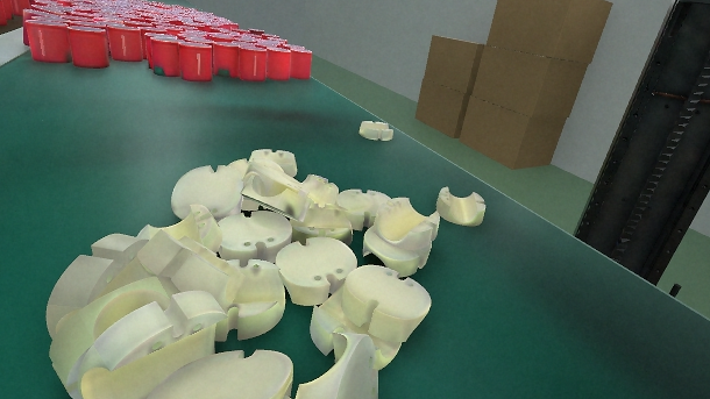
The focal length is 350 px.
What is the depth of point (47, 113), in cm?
22.4
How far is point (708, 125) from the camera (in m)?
0.53
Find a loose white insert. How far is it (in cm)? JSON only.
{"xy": [382, 296], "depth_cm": 10.7}
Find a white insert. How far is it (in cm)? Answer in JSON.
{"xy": [187, 276], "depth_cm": 8.6}
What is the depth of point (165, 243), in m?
0.09
